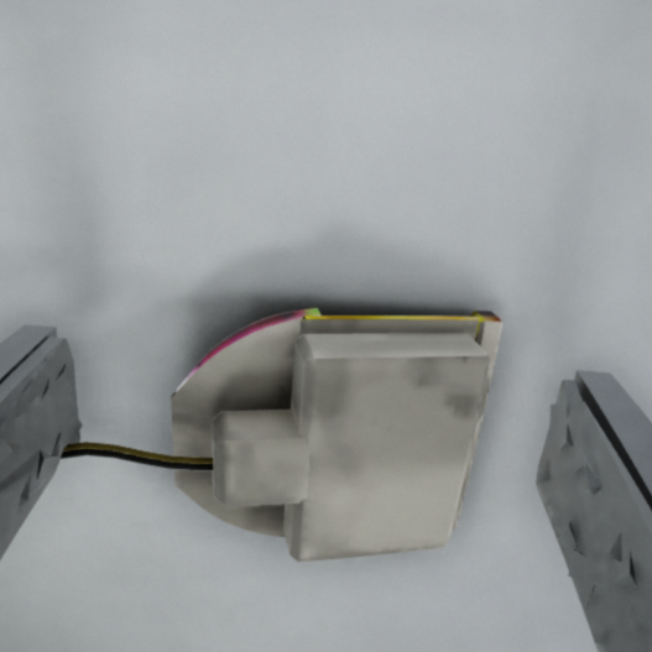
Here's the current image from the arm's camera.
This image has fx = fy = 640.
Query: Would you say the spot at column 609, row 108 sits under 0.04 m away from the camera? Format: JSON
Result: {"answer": false}
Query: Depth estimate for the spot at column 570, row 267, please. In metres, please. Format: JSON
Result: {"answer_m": 0.082}
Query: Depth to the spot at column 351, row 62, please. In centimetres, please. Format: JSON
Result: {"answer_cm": 7.4}
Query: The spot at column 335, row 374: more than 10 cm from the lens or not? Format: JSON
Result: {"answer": false}
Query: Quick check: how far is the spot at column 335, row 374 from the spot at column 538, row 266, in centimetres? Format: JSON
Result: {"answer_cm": 3.2}
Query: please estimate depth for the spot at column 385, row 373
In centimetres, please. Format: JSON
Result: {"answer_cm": 7.4}
